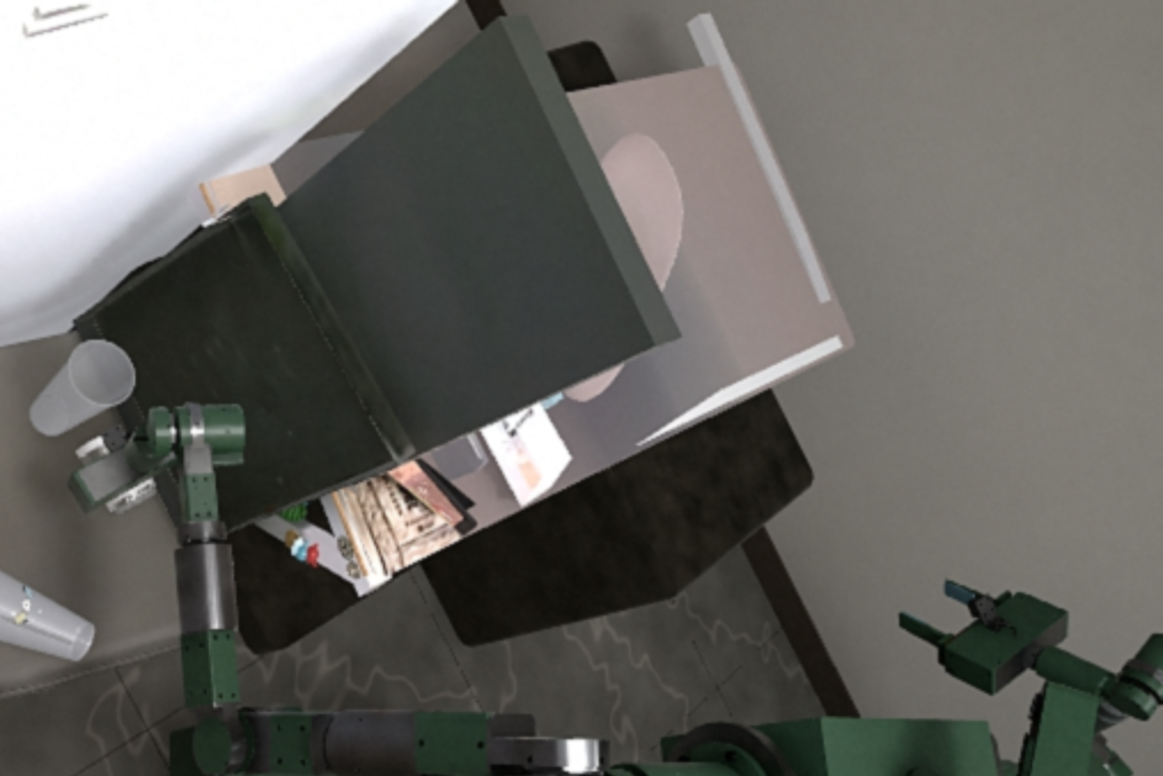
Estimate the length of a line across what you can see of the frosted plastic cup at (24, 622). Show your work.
Physical size ≈ 6.6 cm
Edges: (11, 644), (41, 594)
Size in pixels = √((41 − 11)² + (644 − 594)²) = 58 px
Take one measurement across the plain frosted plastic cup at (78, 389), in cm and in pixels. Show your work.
Physical size ≈ 6.6 cm
Edges: (60, 371), (100, 411)
Size in pixels = √((100 − 60)² + (411 − 371)²) = 57 px
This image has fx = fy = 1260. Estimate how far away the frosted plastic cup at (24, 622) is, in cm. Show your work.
Depth = focal length × physical size / size in pixels = 1260 × 6.6 / 58 = 143.4 cm
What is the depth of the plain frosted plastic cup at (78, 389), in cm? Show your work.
Depth = focal length × physical size / size in pixels = 1260 × 6.6 / 57 = 145.9 cm
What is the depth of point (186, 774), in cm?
189.6
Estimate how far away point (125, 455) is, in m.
1.428
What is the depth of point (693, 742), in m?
1.203
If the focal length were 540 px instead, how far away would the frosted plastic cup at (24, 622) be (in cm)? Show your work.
Depth = focal length × physical size / size in pixels = 540 × 6.6 / 58 = 61.4 cm
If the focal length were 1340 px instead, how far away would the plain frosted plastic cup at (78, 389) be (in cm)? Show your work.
Depth = focal length × physical size / size in pixels = 1340 × 6.6 / 57 = 155.2 cm
